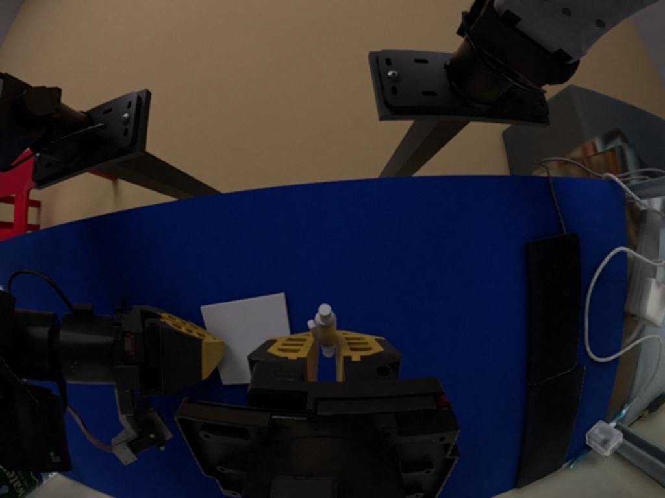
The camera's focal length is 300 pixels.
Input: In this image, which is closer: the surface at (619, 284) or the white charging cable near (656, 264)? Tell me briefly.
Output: The white charging cable near (656, 264), it seems.
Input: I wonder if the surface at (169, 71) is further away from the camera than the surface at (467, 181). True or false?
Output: True.
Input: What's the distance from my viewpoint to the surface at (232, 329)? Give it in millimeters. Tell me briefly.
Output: About 252 millimeters.
